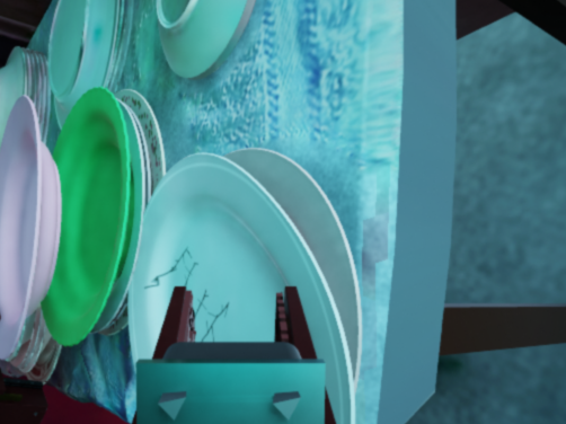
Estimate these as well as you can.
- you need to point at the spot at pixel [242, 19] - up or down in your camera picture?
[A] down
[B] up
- [B]
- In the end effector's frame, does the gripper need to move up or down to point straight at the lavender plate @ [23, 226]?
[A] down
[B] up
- [A]
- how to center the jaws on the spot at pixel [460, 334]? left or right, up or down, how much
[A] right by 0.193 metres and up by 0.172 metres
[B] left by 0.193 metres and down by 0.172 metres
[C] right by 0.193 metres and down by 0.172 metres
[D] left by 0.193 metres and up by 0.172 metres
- [C]
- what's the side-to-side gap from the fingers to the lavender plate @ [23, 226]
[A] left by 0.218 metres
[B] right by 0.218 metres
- [A]
